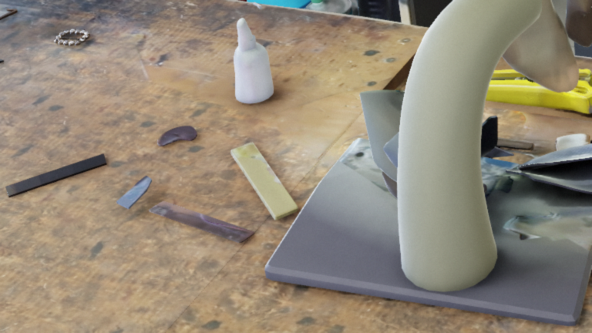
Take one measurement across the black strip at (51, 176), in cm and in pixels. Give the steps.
Physical size ≈ 8.0 cm
Edges: (7, 192), (105, 158)
Apparent size = √((105 − 7)² + (192 − 158)²) = 104 px
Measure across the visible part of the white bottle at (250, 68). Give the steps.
Physical size ≈ 2.9 cm
Edges: (234, 69), (270, 68)
Apparent size = √((270 − 234)² + (69 − 68)²) = 36 px
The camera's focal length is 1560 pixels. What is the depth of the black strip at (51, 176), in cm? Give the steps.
Depth = focal length × physical size ÷ apparent size = 1560 × 8.0 ÷ 104 = 120.0 cm
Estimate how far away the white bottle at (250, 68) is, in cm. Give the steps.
Depth = focal length × physical size ÷ apparent size = 1560 × 2.9 ÷ 36 = 125.7 cm
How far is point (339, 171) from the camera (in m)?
1.14
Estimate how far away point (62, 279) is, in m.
1.11
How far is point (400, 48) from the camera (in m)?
1.31
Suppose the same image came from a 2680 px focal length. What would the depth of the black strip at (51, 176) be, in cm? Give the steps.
Depth = focal length × physical size ÷ apparent size = 2680 × 8.0 ÷ 104 = 206.2 cm
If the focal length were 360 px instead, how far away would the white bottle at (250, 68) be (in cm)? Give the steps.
Depth = focal length × physical size ÷ apparent size = 360 × 2.9 ÷ 36 = 29.0 cm
